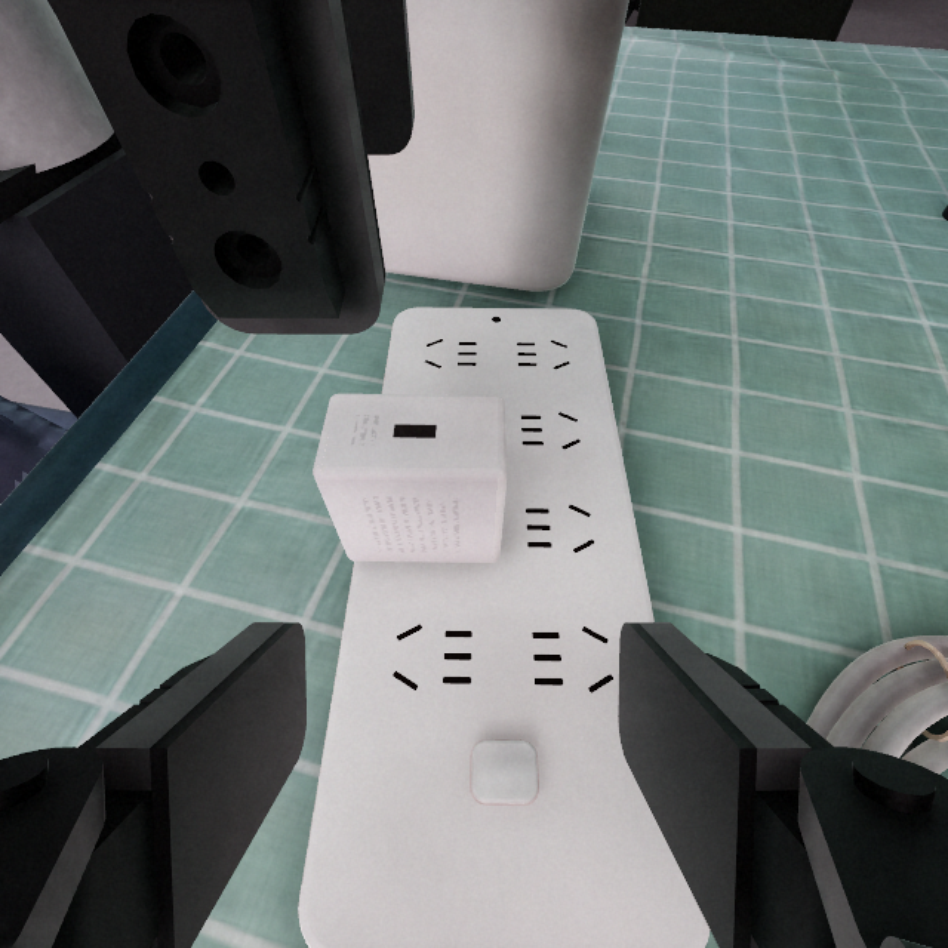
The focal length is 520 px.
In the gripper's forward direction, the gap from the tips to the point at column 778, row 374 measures 0.175 m.
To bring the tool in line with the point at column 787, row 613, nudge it right.
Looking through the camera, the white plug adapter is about 0.130 m away.
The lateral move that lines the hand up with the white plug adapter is 0.003 m to the left.
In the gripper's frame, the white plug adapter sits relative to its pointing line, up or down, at 0.027 m up.
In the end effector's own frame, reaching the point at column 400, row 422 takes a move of 0.017 m to the left, 0.044 m up and 0.056 m forward.
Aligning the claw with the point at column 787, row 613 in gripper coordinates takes 0.111 m to the right and 0.021 m down.
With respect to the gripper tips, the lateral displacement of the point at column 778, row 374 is 0.148 m to the right.
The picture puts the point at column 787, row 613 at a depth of 0.182 m.
